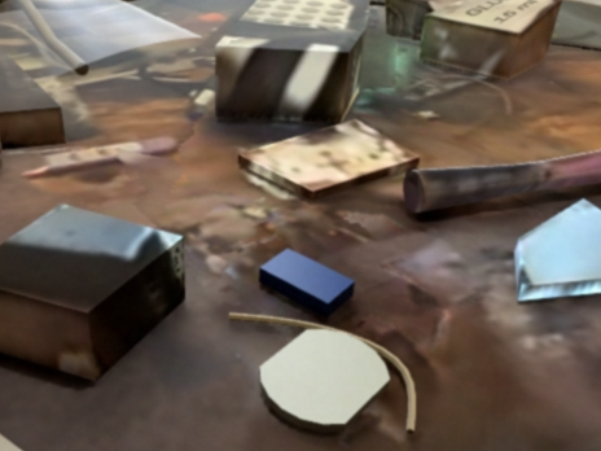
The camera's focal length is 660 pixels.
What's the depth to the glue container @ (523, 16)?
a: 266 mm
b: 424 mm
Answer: a
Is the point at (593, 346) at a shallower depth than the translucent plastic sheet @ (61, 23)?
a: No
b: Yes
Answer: b
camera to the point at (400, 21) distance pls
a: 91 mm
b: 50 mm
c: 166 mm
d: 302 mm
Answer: d
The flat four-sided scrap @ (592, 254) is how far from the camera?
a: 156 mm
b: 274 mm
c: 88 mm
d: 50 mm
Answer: a
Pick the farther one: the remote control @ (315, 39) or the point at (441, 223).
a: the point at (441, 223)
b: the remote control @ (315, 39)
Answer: b
